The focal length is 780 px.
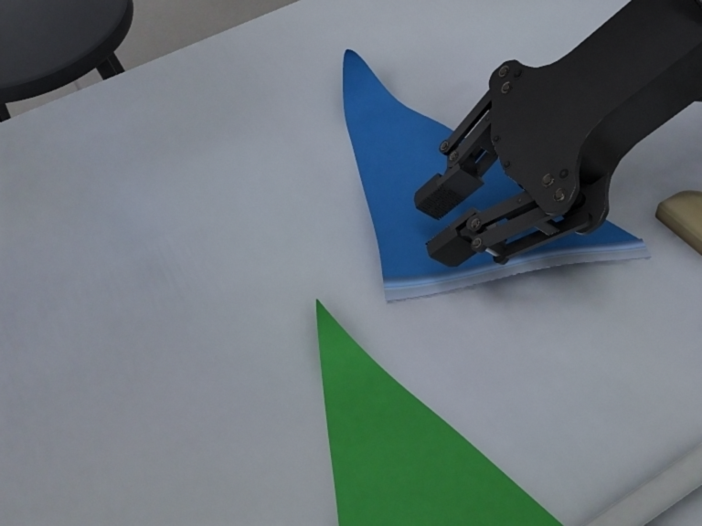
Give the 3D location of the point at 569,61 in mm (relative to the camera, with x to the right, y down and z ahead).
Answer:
(92, -85, 327)

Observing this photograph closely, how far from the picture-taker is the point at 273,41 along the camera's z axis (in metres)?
0.535

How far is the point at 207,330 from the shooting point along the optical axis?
1.278 feet

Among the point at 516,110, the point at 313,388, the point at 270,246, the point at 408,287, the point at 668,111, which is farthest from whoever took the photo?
the point at 270,246

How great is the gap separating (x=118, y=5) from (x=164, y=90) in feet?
2.188

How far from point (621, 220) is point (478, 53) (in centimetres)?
16.1

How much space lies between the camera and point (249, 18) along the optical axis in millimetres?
1847

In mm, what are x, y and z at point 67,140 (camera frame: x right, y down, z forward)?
(-179, -78, 492)

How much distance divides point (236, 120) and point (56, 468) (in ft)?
0.770

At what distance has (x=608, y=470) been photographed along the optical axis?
324 mm

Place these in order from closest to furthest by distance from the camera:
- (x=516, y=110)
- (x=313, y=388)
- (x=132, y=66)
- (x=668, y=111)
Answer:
(x=668, y=111) → (x=516, y=110) → (x=313, y=388) → (x=132, y=66)

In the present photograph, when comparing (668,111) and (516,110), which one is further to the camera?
(516,110)

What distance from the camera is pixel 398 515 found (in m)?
0.320

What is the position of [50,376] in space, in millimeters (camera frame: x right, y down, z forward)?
(-147, 56, 382)

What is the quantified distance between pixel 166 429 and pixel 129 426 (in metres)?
0.018

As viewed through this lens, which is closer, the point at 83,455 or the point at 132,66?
the point at 83,455

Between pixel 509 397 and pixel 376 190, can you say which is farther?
pixel 376 190

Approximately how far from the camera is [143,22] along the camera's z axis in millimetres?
1883

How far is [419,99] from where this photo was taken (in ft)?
1.582

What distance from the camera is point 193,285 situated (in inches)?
16.07

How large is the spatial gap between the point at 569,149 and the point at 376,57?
23.2 centimetres

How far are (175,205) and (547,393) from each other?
23.1cm

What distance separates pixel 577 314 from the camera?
14.70 inches
